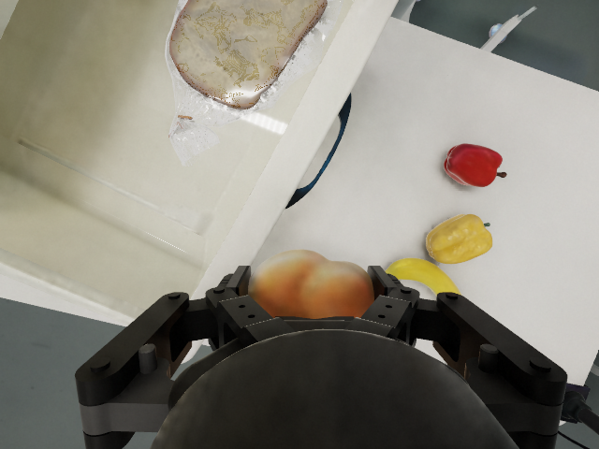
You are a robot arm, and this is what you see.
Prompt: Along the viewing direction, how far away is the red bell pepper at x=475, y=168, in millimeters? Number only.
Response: 464

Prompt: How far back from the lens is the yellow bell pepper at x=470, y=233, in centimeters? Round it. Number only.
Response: 47

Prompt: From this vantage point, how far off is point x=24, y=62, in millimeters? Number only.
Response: 303

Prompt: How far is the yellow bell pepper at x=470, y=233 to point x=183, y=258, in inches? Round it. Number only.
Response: 16

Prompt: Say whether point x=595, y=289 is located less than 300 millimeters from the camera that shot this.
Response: Nope

